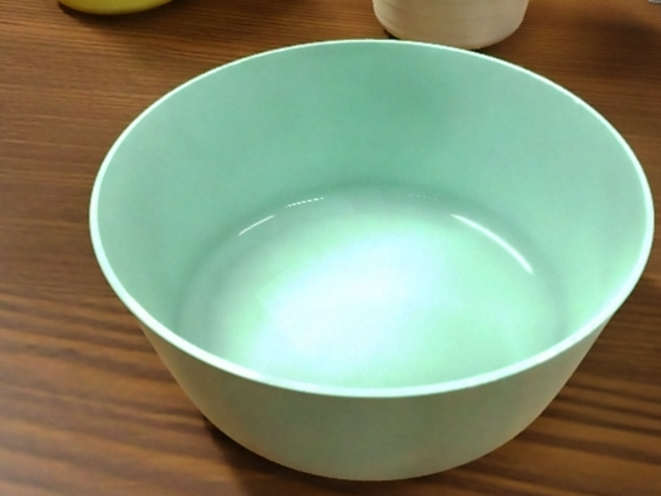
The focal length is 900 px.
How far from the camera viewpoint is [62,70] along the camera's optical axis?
321 millimetres

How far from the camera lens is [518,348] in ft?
0.71

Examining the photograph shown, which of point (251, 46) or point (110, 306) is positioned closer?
point (110, 306)

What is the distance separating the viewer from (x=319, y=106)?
0.24 meters

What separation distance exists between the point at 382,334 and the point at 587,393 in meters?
0.05

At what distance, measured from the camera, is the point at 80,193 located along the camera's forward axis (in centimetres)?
27.0

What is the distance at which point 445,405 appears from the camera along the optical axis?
0.513ft

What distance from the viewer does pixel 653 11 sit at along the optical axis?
1.138ft

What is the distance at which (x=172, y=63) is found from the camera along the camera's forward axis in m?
0.32

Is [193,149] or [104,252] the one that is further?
[193,149]

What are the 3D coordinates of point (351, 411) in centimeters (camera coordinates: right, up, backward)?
(0.4, -2.9, -15.6)

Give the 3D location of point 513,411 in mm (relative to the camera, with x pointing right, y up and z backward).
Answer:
(35, -32, -172)

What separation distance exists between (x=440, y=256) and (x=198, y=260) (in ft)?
0.21

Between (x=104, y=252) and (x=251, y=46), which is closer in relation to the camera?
(x=104, y=252)

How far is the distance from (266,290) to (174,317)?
0.03 m

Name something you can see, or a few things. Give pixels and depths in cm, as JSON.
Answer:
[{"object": "mint green bowl", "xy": [269, 241], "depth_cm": 24.6}]

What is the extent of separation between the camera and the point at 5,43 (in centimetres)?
33.6

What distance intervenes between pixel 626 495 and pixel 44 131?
0.21 m
